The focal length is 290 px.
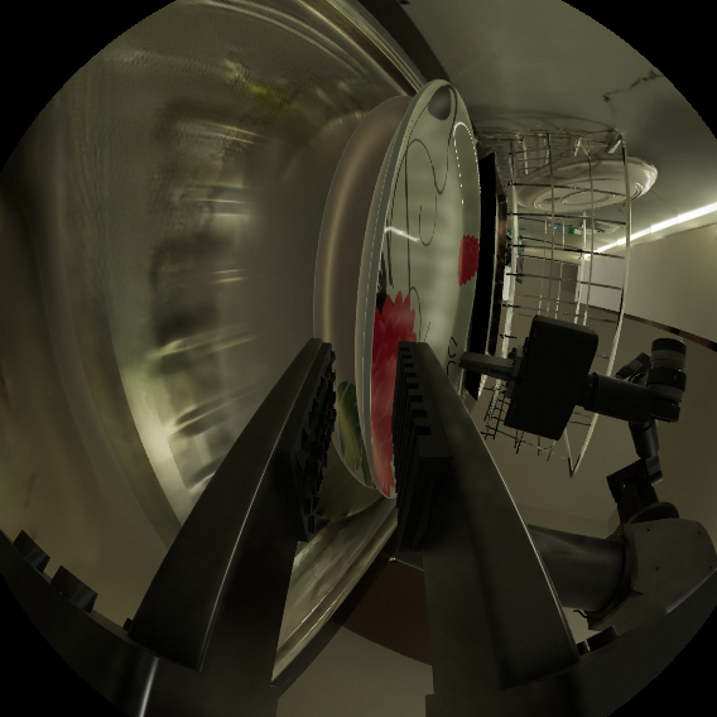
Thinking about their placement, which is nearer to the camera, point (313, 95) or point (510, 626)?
point (510, 626)

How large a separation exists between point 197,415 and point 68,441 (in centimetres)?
18.6

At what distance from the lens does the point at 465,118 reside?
157 mm

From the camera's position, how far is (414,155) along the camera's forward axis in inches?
4.80

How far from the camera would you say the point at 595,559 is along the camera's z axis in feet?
0.991

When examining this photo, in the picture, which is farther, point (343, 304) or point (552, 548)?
point (552, 548)

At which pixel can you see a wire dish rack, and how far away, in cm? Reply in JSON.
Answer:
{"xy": [615, 342], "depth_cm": 28.4}

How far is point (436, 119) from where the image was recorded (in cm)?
13.2

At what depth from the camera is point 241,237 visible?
0.086 metres

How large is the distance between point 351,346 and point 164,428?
97 millimetres

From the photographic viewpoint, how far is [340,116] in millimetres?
109

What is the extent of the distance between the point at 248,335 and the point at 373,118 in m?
0.108

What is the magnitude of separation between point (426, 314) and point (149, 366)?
17.0 cm

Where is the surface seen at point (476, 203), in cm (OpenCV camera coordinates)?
(12.7, -17.0, 26.6)

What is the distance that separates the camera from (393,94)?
0.142 meters

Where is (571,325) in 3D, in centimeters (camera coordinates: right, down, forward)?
(23.3, -4.0, 25.6)

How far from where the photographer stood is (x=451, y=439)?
35 mm

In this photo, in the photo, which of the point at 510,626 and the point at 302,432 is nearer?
the point at 510,626
